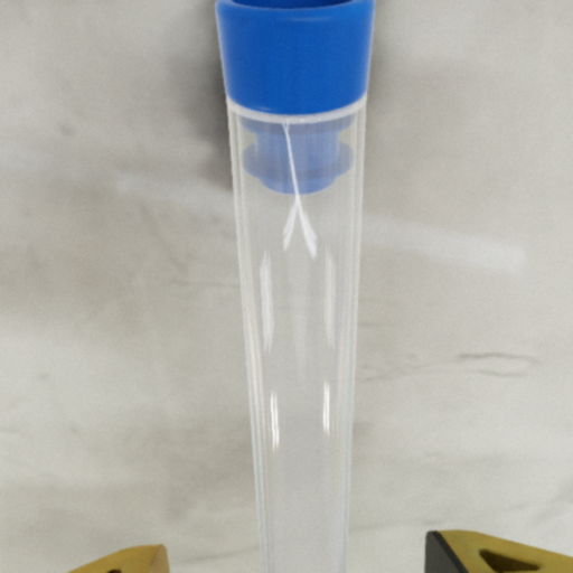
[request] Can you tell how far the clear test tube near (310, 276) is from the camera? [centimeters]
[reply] 7.8 centimeters.
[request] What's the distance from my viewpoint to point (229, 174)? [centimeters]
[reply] 8.7 centimeters.
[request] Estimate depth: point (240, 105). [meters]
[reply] 0.070 meters.
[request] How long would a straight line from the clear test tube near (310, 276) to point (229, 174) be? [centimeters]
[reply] 1.9 centimeters.
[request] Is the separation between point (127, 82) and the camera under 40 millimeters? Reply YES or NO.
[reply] NO.
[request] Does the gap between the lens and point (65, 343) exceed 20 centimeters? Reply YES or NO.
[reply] NO.
